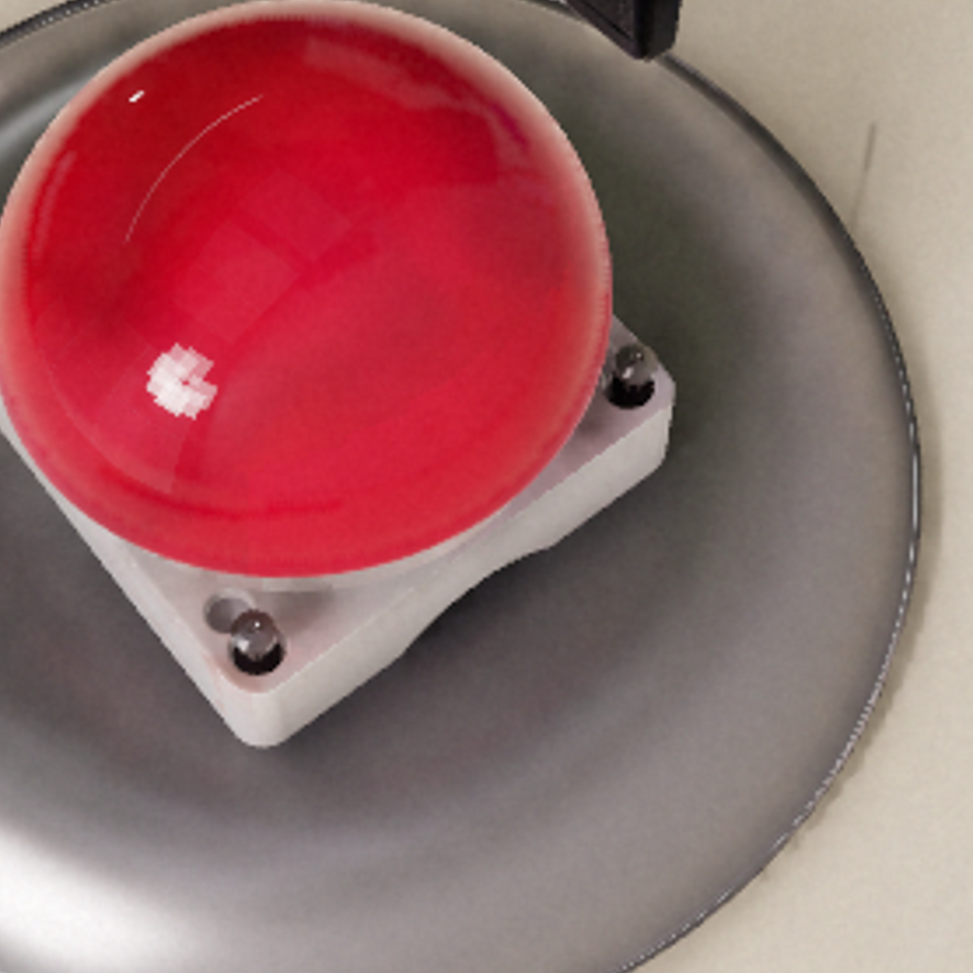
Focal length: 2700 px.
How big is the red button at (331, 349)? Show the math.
Actual span ≈ 9.2 cm
Edges: (119, 59), (493, 569)
Span in the image = √((493 − 119)² + (569 − 59)²) = 632 px
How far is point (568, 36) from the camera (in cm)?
47.8
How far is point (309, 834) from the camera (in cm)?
39.0
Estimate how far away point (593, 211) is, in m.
0.39
